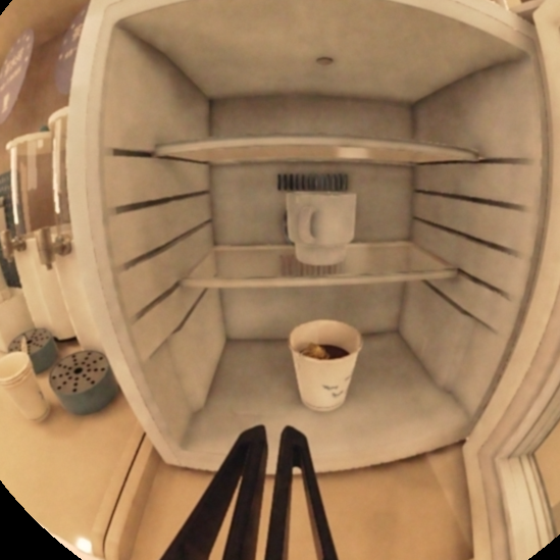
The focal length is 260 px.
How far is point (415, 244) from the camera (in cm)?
35.5
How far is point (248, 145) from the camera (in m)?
0.184
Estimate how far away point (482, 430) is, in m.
0.176
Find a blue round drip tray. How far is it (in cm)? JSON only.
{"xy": [71, 378], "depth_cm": 25.0}
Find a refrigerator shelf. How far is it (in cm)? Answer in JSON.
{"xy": [383, 260], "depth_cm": 28.7}
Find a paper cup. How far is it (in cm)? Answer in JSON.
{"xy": [327, 387], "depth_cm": 23.8}
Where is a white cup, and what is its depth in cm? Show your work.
Pixel: (323, 223)
Edges: (287, 228), (353, 228)
Size in the image = 353 - 287 = 66 px
Actual size: about 6.8 cm
Depth = focal length * actual size / size in the image = 260 * 6.8 / 66 = 26.8 cm
